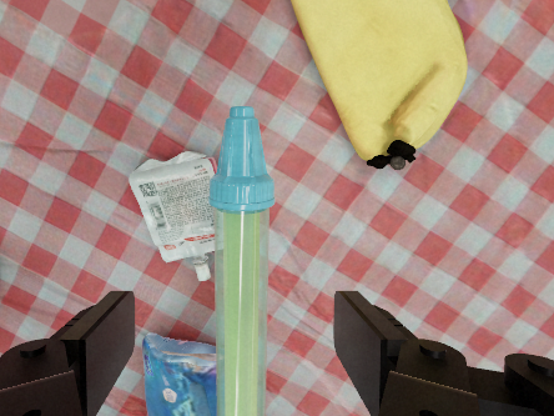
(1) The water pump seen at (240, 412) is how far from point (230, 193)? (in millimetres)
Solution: 113 millimeters
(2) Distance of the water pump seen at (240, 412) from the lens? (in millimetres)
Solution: 175 millimeters
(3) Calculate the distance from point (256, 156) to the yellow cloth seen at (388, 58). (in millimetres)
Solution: 238 millimeters
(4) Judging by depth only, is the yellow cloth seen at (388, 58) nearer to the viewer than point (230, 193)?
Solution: No
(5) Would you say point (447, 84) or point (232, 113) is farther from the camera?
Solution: Point (447, 84)
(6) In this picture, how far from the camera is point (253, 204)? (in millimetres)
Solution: 146 millimeters
